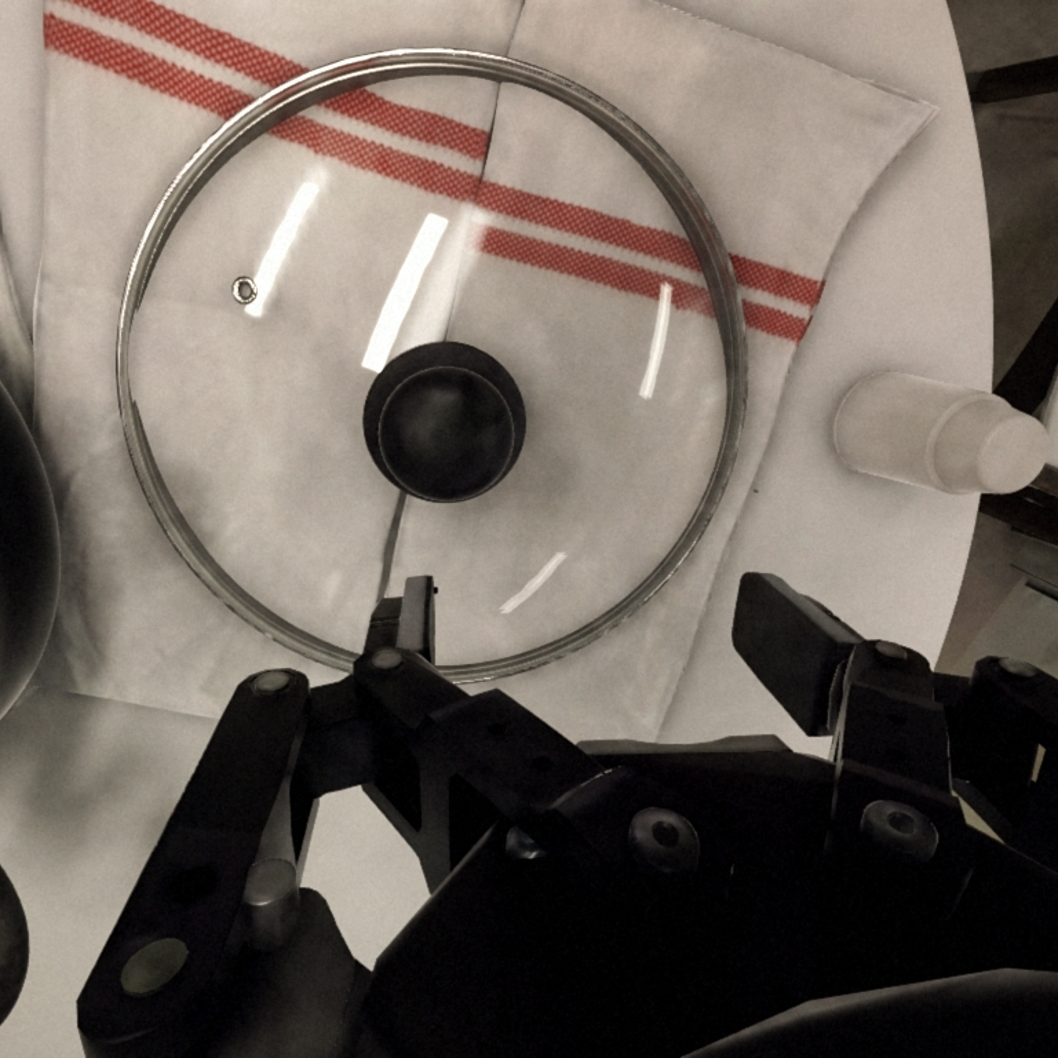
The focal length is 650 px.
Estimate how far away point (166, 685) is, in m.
0.298
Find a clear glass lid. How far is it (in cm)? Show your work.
Pixel: (561, 335)
Endpoints: (117, 331), (747, 396)
Size in the image = sqrt((747 - 117)^2 + (396 - 331)^2) = 633 px
Real size ≈ 24.1 cm
Distance = focal length * real size / size in the image = 650 * 24.1 / 633 = 24.7 cm
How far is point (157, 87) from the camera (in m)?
0.220
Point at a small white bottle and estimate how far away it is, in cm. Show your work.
Pixel: (937, 442)
Endpoints: (927, 487), (951, 384)
Size in the image = sqrt((951 - 927)^2 + (487 - 384)^2) = 106 px
Real size ≈ 3.9 cm
Distance = focal length * real size / size in the image = 650 * 3.9 / 106 = 23.9 cm
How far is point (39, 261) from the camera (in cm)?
24.4
